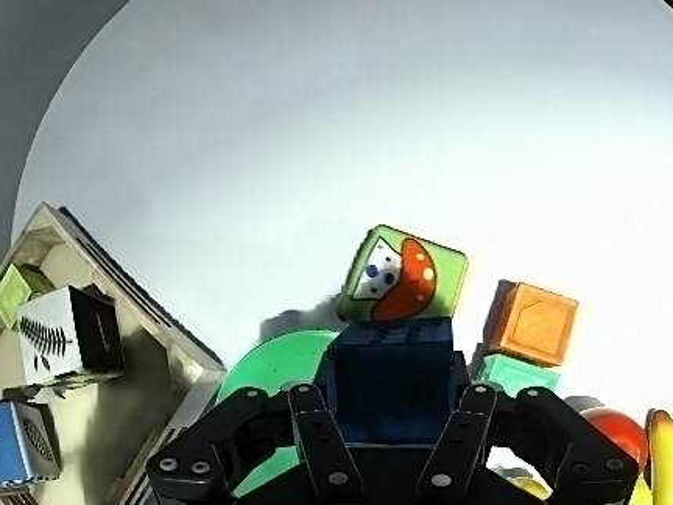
1. Is point (648, 91) nearer the camera than the fern-print cube at (80, 328) is?
No
2. In three-dimensional space, how far apart are the orange block at (539, 312) and the yellow banana at (665, 460) in m?
0.187
3. Identify the one closer to the camera: point (471, 331) or the orange block at (539, 312).
orange block at (539, 312)
4. Where along the depth axis is the yellow banana at (665, 460), counting from the camera in m?
0.268
5. How far away from the viewer does point (226, 10) sit in m?
0.531
6. What's the depth of point (394, 455) in this frame in m?
0.119
7. How far off is point (532, 38) from whoever took this picture in m?
0.445
8. Which of point (505, 401) and point (407, 485) is at the front, depth-wise?
point (407, 485)
